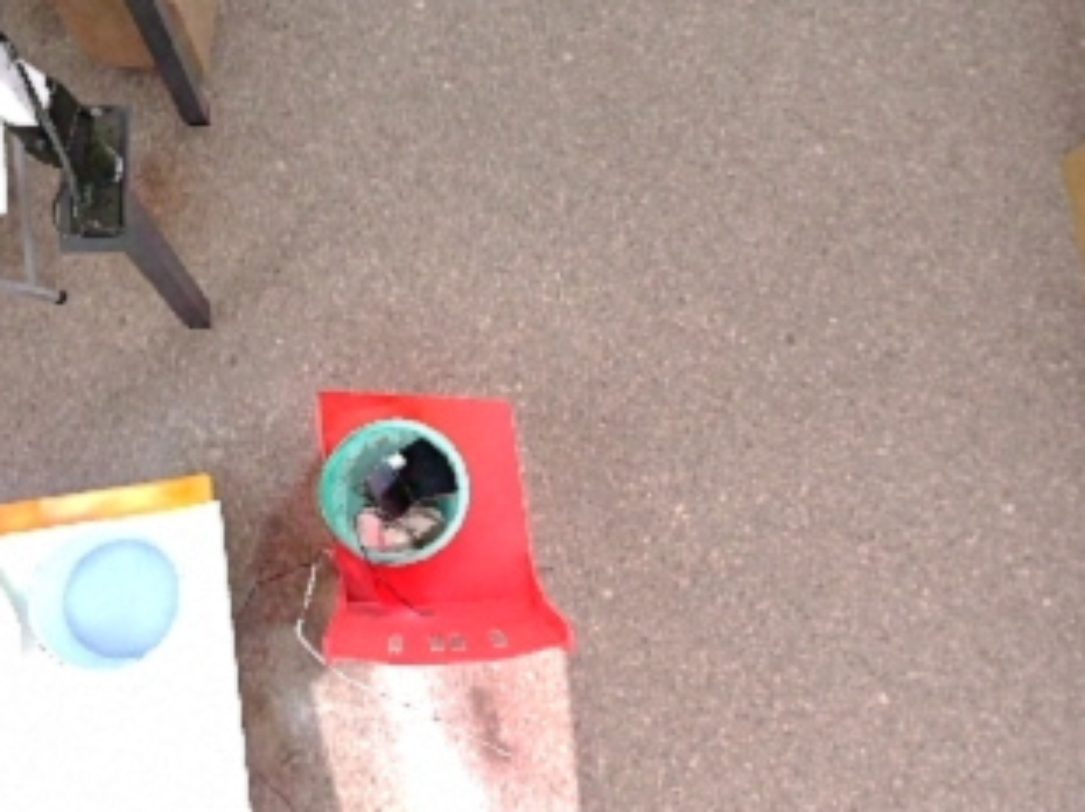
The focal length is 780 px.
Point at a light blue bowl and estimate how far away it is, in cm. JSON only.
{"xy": [120, 596], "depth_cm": 107.6}
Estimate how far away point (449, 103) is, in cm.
172.5
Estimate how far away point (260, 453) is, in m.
1.621
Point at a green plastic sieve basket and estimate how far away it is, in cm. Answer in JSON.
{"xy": [456, 505], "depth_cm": 128.6}
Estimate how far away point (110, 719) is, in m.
1.052
